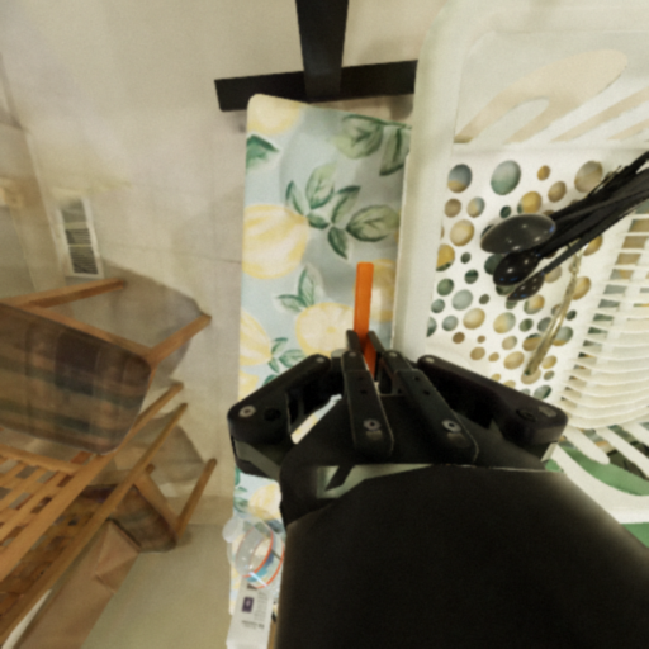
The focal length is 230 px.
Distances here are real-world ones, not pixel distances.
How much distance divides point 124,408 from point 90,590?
2.193 feet

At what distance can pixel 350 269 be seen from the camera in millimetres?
239

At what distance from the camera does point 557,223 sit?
18.6cm

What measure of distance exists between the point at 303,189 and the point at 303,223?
0.029 meters

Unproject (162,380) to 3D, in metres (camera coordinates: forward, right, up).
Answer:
(1.164, -0.824, -0.288)

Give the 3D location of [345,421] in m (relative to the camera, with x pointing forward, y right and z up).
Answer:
(0.085, 0.008, -0.036)

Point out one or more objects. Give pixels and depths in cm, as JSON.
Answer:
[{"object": "orange strip", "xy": [359, 316], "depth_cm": 15.9}, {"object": "chair", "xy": [145, 522], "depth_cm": 89.0}, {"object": "white plastic container", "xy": [482, 65], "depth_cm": 11.0}]

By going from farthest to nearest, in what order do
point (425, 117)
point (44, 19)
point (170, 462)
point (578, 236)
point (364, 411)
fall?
point (170, 462)
point (44, 19)
point (578, 236)
point (425, 117)
point (364, 411)

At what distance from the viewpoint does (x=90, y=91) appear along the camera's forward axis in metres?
0.754

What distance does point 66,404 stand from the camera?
2.137ft

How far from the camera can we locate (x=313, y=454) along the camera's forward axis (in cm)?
7.1

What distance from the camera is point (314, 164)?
0.205 meters

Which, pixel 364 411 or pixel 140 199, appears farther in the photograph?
pixel 140 199

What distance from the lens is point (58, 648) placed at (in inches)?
26.12

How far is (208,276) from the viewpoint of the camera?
97.5 cm

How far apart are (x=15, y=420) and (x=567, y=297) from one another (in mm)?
1271

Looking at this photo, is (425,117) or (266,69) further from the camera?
(266,69)

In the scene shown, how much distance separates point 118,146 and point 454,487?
126.0 cm
